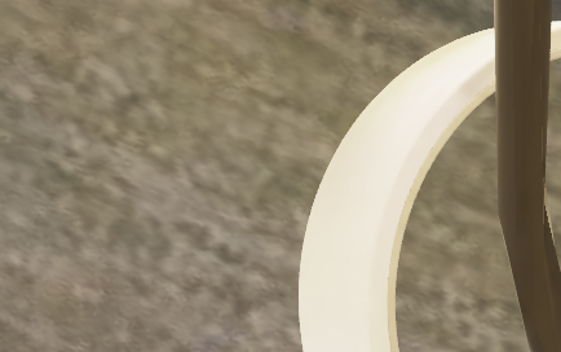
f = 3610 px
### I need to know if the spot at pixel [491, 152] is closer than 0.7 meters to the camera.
No

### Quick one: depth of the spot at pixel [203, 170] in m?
1.50 meters

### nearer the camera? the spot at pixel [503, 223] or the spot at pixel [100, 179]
The spot at pixel [503, 223]

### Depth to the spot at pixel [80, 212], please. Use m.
1.49 meters

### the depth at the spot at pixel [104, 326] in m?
1.48 meters

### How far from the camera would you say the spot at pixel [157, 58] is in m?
1.51 meters

